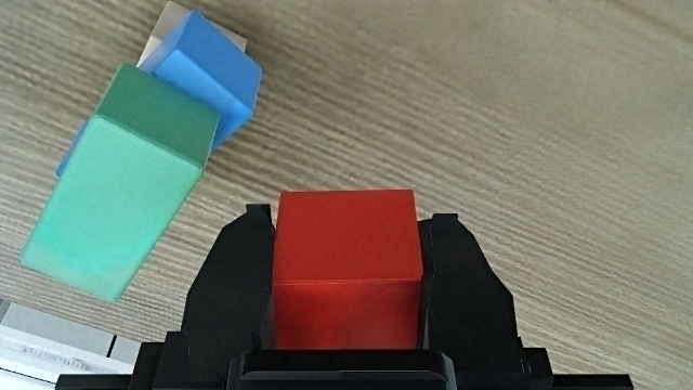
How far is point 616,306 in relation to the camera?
334mm

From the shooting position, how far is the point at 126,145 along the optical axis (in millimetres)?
181

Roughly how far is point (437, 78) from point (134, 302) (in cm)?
17.0

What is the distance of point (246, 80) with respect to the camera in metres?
0.22

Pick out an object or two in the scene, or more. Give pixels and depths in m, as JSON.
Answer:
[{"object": "green block", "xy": [81, 248], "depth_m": 0.201}, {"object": "blue block", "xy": [206, 76], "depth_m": 0.204}]

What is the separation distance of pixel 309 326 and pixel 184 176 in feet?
0.20

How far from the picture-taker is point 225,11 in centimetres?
25.3

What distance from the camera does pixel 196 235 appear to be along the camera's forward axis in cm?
31.2

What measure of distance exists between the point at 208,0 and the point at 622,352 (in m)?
0.25

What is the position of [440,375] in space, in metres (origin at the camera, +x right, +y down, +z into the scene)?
(0.011, 0.022, 0.090)

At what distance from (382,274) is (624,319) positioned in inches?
9.29

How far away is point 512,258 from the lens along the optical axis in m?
0.32

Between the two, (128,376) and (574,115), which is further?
(574,115)

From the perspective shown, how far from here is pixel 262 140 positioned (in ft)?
0.93

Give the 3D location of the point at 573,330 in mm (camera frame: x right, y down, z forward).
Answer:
(105, 63, 344)

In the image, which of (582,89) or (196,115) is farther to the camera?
(582,89)

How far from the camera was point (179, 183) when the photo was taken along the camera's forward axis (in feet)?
0.62

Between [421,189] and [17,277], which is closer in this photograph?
[421,189]
